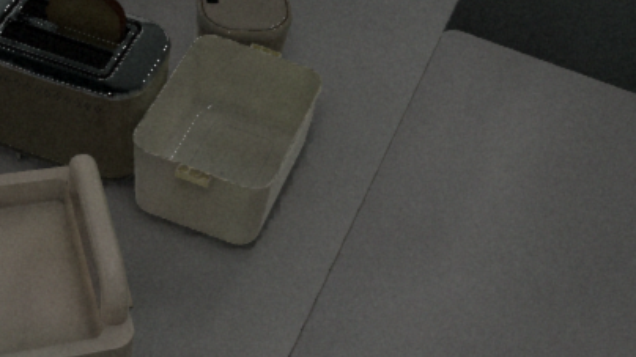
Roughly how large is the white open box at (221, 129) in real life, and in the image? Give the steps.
Physical size ≈ 27.1 cm
Edge pixels: (176, 221), (263, 47)
Apparent size = √((263 - 176)² + (221 - 47)²) = 195 px
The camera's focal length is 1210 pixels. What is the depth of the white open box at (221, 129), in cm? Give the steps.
Distance from the camera = focal length × physical size / apparent size = 1210 × 27.1 / 195 = 168.2 cm
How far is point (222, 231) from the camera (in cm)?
155.2
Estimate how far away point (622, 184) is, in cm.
179.3
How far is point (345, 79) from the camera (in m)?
1.84
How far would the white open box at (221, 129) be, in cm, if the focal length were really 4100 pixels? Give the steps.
Distance from the camera = focal length × physical size / apparent size = 4100 × 27.1 / 195 = 569.8 cm
